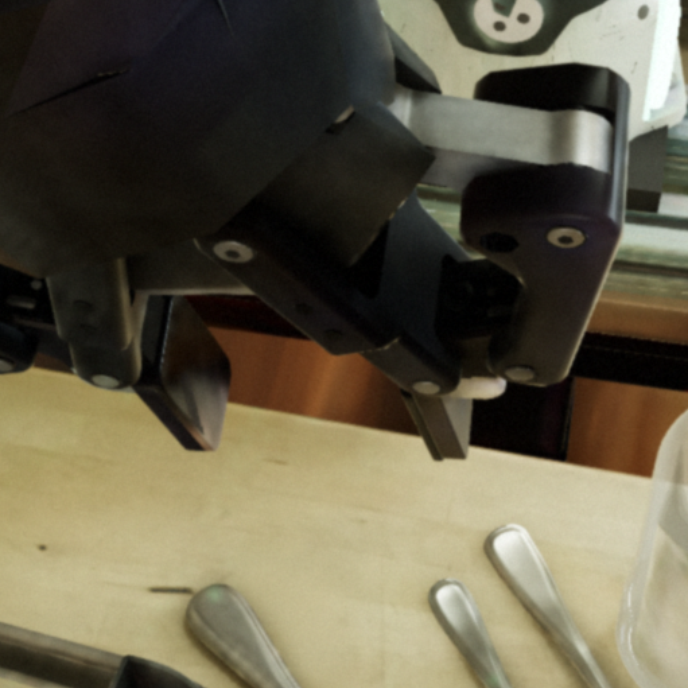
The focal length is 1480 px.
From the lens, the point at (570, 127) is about 21.3 centimetres away.
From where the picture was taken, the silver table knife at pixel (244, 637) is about 67.0 centimetres away.
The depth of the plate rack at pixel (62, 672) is 58.9 centimetres.
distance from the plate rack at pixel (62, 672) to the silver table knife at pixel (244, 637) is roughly 10.4 centimetres
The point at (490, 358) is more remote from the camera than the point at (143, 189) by 7.4 centimetres.
